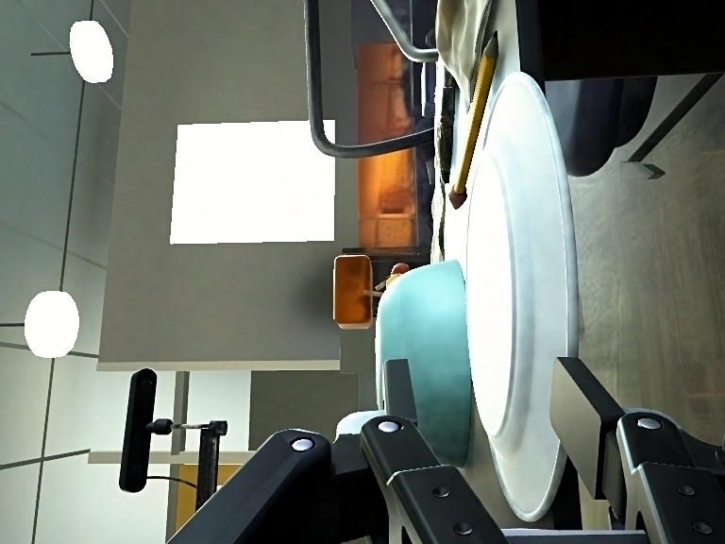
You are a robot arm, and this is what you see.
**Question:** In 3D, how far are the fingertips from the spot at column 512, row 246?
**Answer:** 0.058 m

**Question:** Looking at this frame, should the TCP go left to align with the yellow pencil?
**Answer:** no

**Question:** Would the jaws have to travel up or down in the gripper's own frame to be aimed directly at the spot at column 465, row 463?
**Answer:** down

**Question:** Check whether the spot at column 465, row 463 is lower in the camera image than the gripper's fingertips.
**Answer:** yes

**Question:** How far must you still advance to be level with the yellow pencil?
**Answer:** 0.140 m

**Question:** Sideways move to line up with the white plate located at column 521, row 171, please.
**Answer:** 0.023 m right

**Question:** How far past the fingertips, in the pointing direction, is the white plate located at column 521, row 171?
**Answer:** 0.053 m

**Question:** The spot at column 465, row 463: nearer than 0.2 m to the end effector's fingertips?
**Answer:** no

